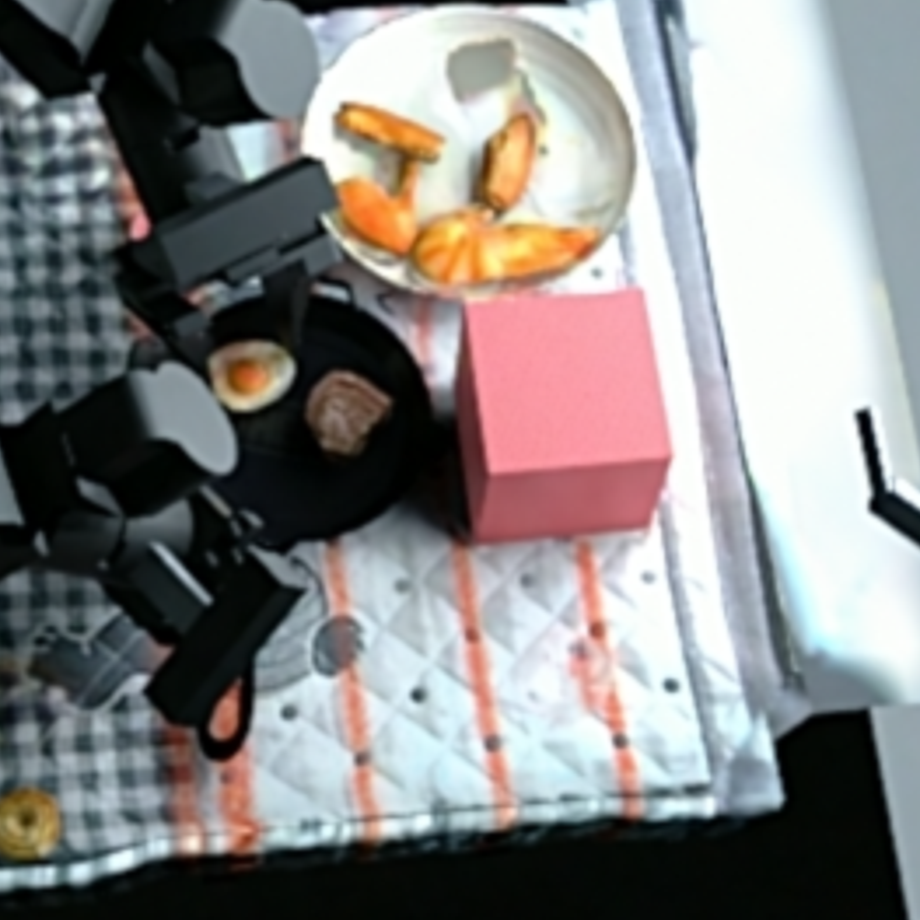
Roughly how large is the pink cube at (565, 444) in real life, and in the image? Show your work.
Real span ≈ 13.5 cm
Endpoints: (550, 294), (575, 534)
Apparent span = √((575 - 550)² + (534 - 294)²) = 241 px
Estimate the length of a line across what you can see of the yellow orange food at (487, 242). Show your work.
Real span ≈ 10.9 cm
Endpoints: (413, 251), (601, 230)
Apparent span = √((601 - 413)² + (251 - 230)²) = 189 px
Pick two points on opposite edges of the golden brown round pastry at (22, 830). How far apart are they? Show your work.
Real span ≈ 3.7 cm
Endpoints: (22, 787), (22, 859)
Apparent span = 859 - 787 = 72 px
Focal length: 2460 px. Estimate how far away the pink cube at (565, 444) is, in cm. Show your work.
Depth = focal length · real span / apparent span = 2460 · 13.5 / 241 = 137.8 cm
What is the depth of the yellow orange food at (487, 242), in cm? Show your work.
Depth = focal length · real span / apparent span = 2460 · 10.9 / 189 = 141.9 cm
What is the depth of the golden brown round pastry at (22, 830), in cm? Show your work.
Depth = focal length · real span / apparent span = 2460 · 3.7 / 72 = 126.4 cm
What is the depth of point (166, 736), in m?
1.300
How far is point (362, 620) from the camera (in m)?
1.332
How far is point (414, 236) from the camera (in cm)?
141.3
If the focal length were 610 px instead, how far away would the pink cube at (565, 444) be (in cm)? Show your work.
Depth = focal length · real span / apparent span = 610 · 13.5 / 241 = 34.2 cm
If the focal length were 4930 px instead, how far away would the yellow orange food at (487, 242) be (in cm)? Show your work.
Depth = focal length · real span / apparent span = 4930 · 10.9 / 189 = 284.3 cm
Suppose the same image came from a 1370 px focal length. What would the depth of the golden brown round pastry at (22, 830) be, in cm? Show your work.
Depth = focal length · real span / apparent span = 1370 · 3.7 / 72 = 70.4 cm
